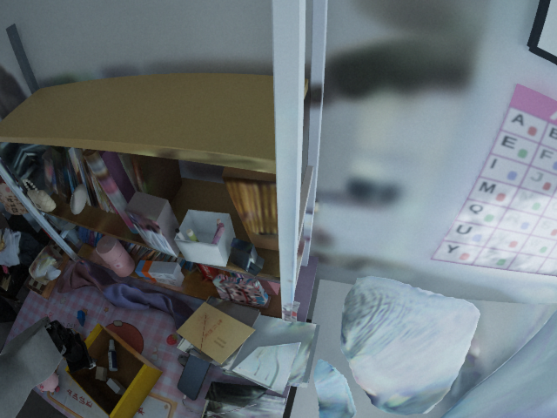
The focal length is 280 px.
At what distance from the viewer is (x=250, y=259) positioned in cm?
59.8

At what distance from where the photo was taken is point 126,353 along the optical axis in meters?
0.789

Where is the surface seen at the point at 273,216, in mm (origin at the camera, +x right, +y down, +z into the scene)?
(-9, 14, 544)

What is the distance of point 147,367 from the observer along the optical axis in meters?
0.675

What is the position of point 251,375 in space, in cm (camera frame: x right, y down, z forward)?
(-7.8, 47.4, 70.8)

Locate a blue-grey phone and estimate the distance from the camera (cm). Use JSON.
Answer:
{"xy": [193, 377], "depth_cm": 71.8}

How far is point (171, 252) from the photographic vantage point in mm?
653

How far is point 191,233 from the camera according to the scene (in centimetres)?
56.2

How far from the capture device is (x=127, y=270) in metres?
0.927

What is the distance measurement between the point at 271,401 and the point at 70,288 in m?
0.903

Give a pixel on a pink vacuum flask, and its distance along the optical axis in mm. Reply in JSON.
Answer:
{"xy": [111, 246], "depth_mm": 837}

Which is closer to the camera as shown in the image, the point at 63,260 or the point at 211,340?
the point at 211,340

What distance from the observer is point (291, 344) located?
2.520 ft

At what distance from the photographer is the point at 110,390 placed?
696 millimetres

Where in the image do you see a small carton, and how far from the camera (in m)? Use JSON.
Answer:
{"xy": [171, 267], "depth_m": 0.879}

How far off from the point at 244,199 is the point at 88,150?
378mm

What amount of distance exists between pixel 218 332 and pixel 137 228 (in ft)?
1.270

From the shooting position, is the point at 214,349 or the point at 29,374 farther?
the point at 214,349

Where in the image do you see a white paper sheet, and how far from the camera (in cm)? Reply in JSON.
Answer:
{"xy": [271, 372], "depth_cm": 71.7}

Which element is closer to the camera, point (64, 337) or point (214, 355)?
point (64, 337)

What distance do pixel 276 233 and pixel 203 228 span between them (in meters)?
0.205

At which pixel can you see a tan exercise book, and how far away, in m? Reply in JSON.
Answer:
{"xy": [224, 330], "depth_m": 0.778}
